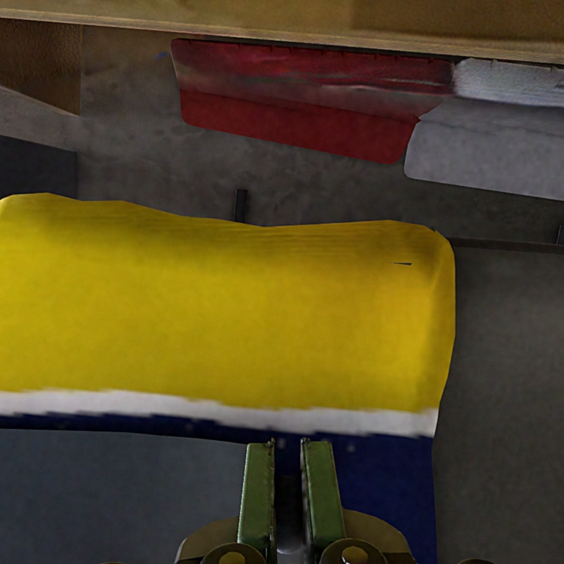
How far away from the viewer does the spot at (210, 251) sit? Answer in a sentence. The estimated depth of the spot at (210, 251) from the camera is 12.9 cm.
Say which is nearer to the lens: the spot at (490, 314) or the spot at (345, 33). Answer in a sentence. Weighing the spot at (490, 314) against the spot at (345, 33) for camera distance, the nearer is the spot at (490, 314).
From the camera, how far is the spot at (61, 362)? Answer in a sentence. The camera is separated from the spot at (61, 362) by 13.4 cm.
